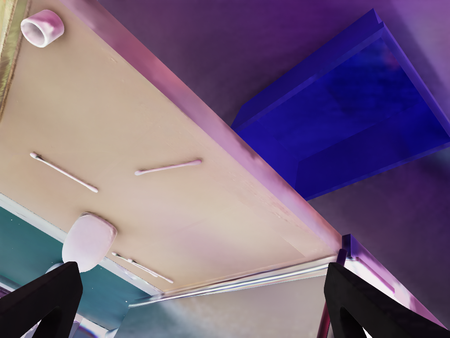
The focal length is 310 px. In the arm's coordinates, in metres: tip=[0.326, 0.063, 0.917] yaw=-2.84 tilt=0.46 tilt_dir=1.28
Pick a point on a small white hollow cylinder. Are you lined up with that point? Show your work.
Small white hollow cylinder: pixel (35, 29)
Going straight down, the gripper lands: above the image
Error right in the image ≈ -0.143 m
Error up in the image ≈ 0.029 m (measured in the arm's xy plane; from this camera angle, the point appears below the landing spot)
Image right, in the arm's axes = (cos(yaw), sin(yaw)) = (cos(-2.84), sin(-2.84)) = (-0.955, -0.297)
Image up, in the arm's axes = (-sin(yaw), cos(yaw)) = (0.297, -0.955)
Move = error right · image right + error up · image up = -0.143 · (-0.955, -0.297) + 0.029 · (0.297, -0.955) = (0.145, 0.015) m
Goal = tip + move = (0.326, 0.063) + (0.145, 0.015) = (0.471, 0.078) m
Length of the move = √(0.145² + 0.015²) = 0.146 m
Lined up (within 0.02 m)? 0.146 ≥ 0.02, so no
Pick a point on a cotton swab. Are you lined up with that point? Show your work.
Cotton swab: pixel (35, 155)
Going straight down, the gripper lands: above the image
Error right in the image ≈ -0.212 m
Error up in the image ≈ -0.103 m
Image right, in the arm's axes = (cos(yaw), sin(yaw)) = (cos(-2.84), sin(-2.84)) = (-0.955, -0.297)
Image up, in the arm's axes = (-sin(yaw), cos(yaw)) = (0.297, -0.955)
Move = error right · image right + error up · image up = -0.212 · (-0.955, -0.297) + (-0.103) · (0.297, -0.955) = (0.172, 0.161) m
Goal = tip + move = (0.326, 0.063) + (0.172, 0.161) = (0.498, 0.224) m
Length of the move = √(0.172² + 0.161²) = 0.236 m
Lined up (within 0.02 m)? 0.236 ≥ 0.02, so no
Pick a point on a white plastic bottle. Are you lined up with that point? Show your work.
White plastic bottle: pixel (86, 234)
Going straight down, the gripper lands: above the image
Error right in the image ≈ -0.172 m
Error up in the image ≈ -0.192 m
Image right, in the arm's axes = (cos(yaw), sin(yaw)) = (cos(-2.84), sin(-2.84)) = (-0.955, -0.297)
Image up, in the arm's axes = (-sin(yaw), cos(yaw)) = (0.297, -0.955)
Move = error right · image right + error up · image up = -0.172 · (-0.955, -0.297) + (-0.192) · (0.297, -0.955) = (0.107, 0.234) m
Goal = tip + move = (0.326, 0.063) + (0.107, 0.234) = (0.433, 0.297) m
Length of the move = √(0.107² + 0.234²) = 0.257 m
Lined up (within 0.02 m)? 0.257 ≥ 0.02, so no
